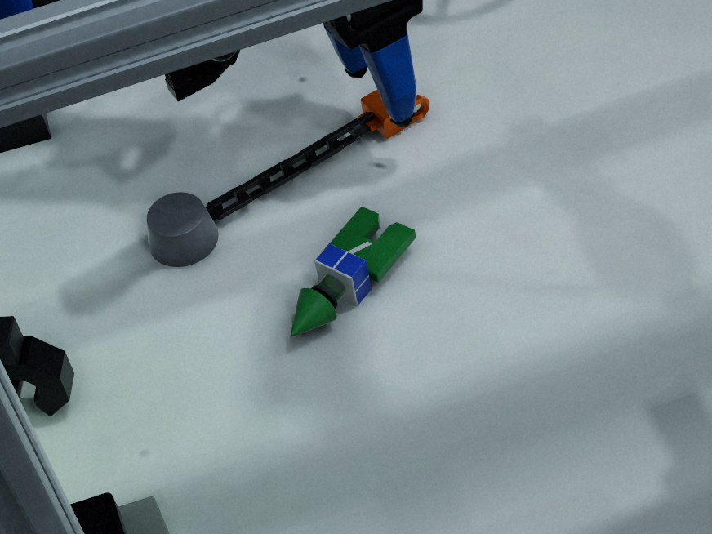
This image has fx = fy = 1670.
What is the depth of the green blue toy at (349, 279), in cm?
80.8
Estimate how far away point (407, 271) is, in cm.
80.4
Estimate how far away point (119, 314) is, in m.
0.814
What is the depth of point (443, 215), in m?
0.823
